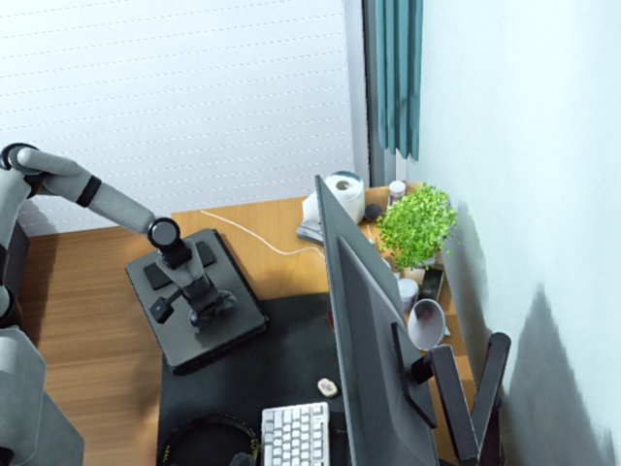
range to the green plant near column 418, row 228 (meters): 1.58
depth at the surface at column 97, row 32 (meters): 2.20
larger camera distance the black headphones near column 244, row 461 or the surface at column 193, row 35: surface at column 193, row 35
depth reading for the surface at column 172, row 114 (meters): 2.47
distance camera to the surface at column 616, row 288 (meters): 0.88
